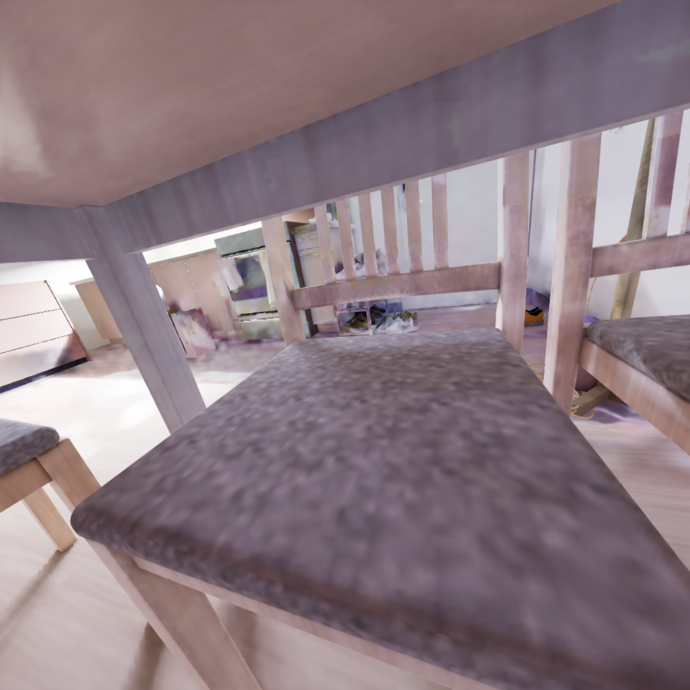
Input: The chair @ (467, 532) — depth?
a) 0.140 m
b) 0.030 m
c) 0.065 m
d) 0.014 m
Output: a) 0.140 m
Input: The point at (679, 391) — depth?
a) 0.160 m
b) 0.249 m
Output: b) 0.249 m
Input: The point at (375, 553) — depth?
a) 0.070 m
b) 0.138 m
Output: b) 0.138 m
